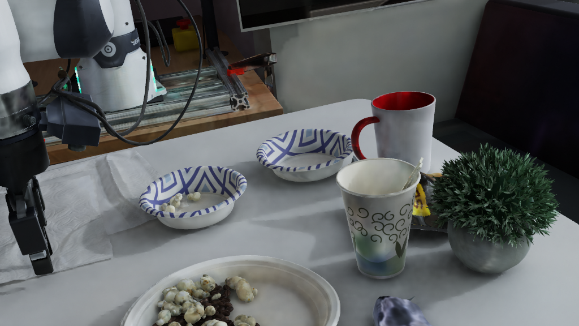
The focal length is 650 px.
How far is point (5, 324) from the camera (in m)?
0.717
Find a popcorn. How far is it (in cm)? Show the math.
Location: (191, 314)
Edge pixels: (184, 319), (212, 306)
Size in the image = sqrt((212 - 184)^2 + (319 - 306)^2) = 31 px
Physical size: about 3.2 cm
Depth = focal length * physical size / size in the image = 650 * 3.2 / 31 = 67.1 cm
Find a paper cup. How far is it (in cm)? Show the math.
Location: (372, 223)
Edge pixels: (360, 272), (381, 157)
Size in the image = sqrt((381 - 360)^2 + (272 - 157)^2) = 117 px
Physical size: about 13.1 cm
Depth = focal length * physical size / size in the image = 650 * 13.1 / 117 = 72.8 cm
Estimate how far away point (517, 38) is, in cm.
160.5
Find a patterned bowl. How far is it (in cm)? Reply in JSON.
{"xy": [205, 178], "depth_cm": 95.6}
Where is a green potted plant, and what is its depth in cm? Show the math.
Location: (487, 235)
Edge pixels: (448, 238), (538, 164)
Size in the image = sqrt((538 - 448)^2 + (238 - 164)^2) = 117 px
Physical size: about 12.5 cm
Depth = focal length * physical size / size in the image = 650 * 12.5 / 117 = 69.4 cm
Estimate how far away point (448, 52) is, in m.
1.746
